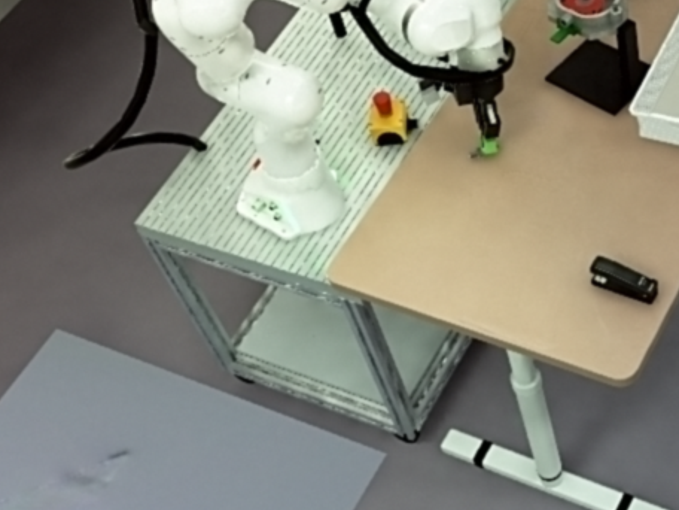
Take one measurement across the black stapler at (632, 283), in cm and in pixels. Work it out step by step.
Actual size ~ 12.2 cm
Endpoints: (589, 267), (657, 292)
Size in the image = sqrt((657 - 589)**2 + (292 - 267)**2) = 72 px
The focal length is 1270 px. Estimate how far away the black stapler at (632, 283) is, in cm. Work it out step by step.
Distance from the camera = focal length * actual size / size in the image = 1270 * 12.2 / 72 = 215.2 cm
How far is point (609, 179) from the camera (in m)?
2.331
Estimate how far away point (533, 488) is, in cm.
286.3
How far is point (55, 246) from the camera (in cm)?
351.4
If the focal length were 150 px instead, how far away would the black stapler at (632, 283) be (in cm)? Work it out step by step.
Distance from the camera = focal length * actual size / size in the image = 150 * 12.2 / 72 = 25.4 cm
